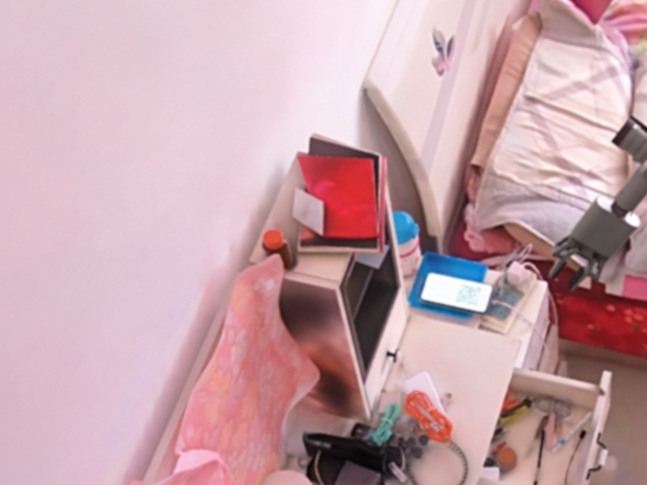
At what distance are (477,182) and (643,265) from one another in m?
0.436

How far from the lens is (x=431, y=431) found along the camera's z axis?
2.890 metres

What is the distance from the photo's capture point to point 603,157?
3.478 metres

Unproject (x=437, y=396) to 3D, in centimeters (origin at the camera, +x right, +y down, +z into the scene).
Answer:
(23.0, 31.2, 294.2)

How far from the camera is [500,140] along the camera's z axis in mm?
3463

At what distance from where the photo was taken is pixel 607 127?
351.6 cm

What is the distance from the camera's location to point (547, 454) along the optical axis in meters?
3.019

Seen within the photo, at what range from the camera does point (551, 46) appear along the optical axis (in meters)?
3.604

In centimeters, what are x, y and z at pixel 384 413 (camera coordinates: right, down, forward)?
(12.3, 34.4, 293.7)

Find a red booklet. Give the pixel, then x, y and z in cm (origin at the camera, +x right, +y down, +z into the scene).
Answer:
(344, 211), at (3.7, -5.4, 259.7)

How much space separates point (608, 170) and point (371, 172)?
101.2 cm

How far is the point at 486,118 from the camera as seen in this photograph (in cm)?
353.0

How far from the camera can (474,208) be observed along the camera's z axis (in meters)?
3.444

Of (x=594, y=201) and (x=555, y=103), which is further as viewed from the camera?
(x=555, y=103)

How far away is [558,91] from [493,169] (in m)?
0.265

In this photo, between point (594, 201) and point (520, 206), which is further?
point (520, 206)

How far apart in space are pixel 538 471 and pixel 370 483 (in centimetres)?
39.0

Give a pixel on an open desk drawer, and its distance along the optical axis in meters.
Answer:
(591, 396), 3.015 meters
